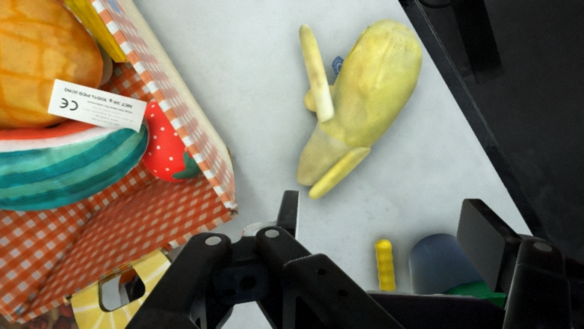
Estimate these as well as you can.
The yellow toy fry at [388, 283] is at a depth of 0.32 m.
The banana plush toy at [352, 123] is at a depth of 0.23 m.
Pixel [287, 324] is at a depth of 0.10 m.
